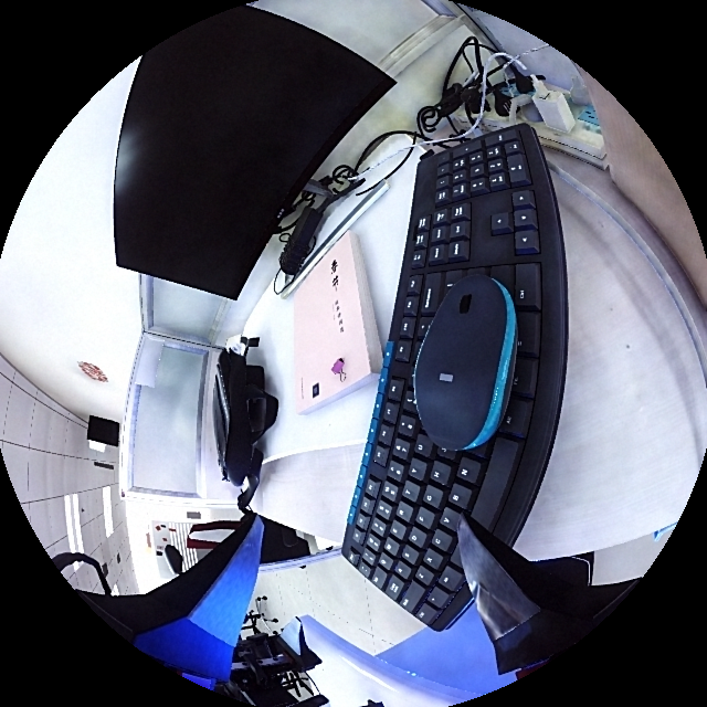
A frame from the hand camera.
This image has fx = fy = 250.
Query: Quick sanity check: the pink book seen at x=347, y=335 more than 20 centimetres out from the camera? (yes/no)
Result: Yes.
Query: Okay, how far behind the black computer monitor seen at x=257, y=141 does the black backpack seen at x=238, y=377 sit?
Result: Around 22.4 centimetres.
Query: Tell me how far into the scene the black power adapter seen at x=312, y=219 sits, measured from the camera.
Result: Around 41.2 centimetres.
Query: So how far away from us is the point at x=377, y=106 in this picture?
Result: Around 27.6 centimetres.
Query: I'm checking: the point at x=154, y=223 further than 10 centimetres from the camera? (yes/no)
Result: Yes.
